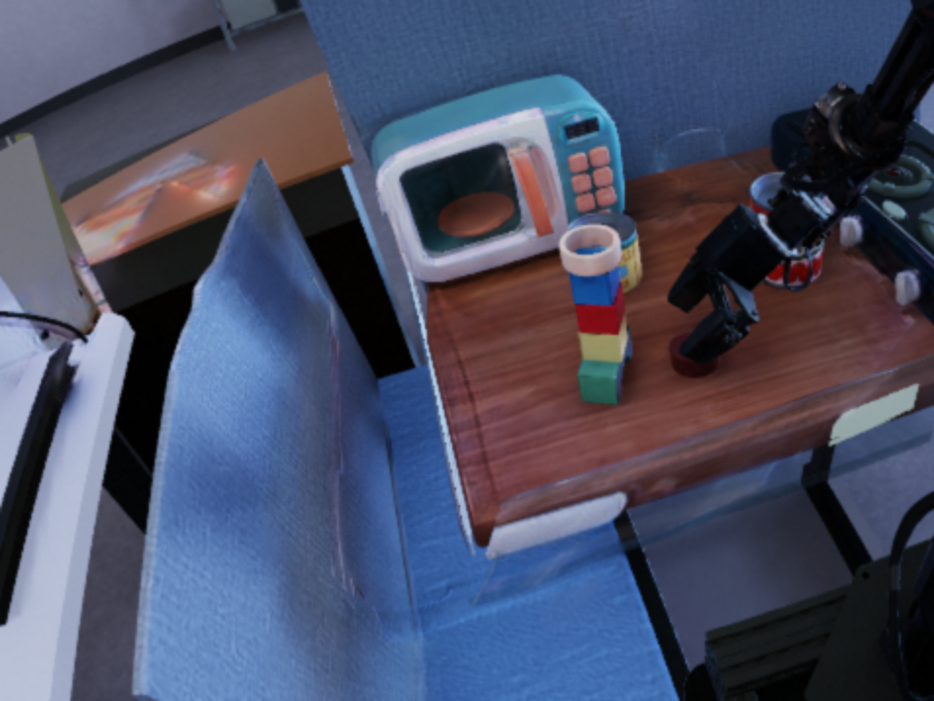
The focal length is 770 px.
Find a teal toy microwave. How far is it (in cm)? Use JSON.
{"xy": [553, 151], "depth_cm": 66.5}
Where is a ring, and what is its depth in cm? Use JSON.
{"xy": [613, 243], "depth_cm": 50.9}
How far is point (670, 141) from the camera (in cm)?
78.8
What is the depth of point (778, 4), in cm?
68.5
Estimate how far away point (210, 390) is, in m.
0.609
